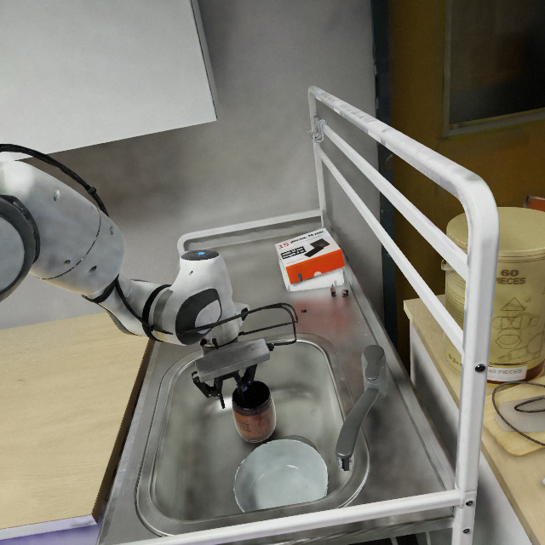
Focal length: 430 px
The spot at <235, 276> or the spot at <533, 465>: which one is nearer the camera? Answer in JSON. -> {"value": "spot at <533, 465>"}
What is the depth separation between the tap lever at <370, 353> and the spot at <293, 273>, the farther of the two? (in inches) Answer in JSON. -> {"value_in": 16.1}
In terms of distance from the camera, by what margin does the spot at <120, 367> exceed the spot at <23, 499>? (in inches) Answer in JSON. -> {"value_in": 11.1}
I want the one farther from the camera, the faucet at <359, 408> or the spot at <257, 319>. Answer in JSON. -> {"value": "spot at <257, 319>"}
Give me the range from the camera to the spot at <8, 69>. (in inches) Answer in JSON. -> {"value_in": 39.7}
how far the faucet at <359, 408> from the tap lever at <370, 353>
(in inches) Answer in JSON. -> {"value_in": 4.8}
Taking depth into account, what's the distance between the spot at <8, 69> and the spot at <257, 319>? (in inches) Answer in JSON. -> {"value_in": 33.3}
